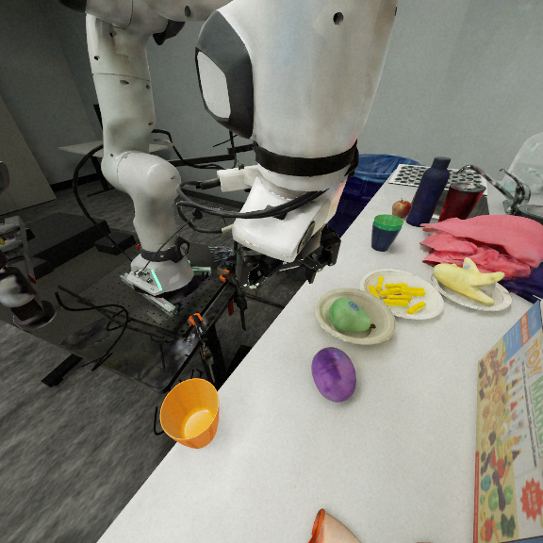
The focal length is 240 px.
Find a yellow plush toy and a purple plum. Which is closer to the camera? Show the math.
Yellow plush toy: pixel (455, 278), depth ≈ 56.2 cm
Purple plum: pixel (338, 375), depth ≈ 37.5 cm
Comparison: 37.5 < 56.2
Closer: purple plum
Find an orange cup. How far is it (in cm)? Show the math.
Location: (179, 411)
Opposite edges: (160, 413), (218, 413)
Apparent size = 218 - 160 = 58 px
True size ≈ 8.0 cm
Distance = focal length · true size / apparent size = 240 · 8.0 / 58 = 33.1 cm
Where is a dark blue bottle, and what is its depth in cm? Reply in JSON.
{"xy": [426, 195], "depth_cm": 79.7}
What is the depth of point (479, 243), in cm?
65.1
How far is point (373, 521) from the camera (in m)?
0.289
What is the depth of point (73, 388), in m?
1.344
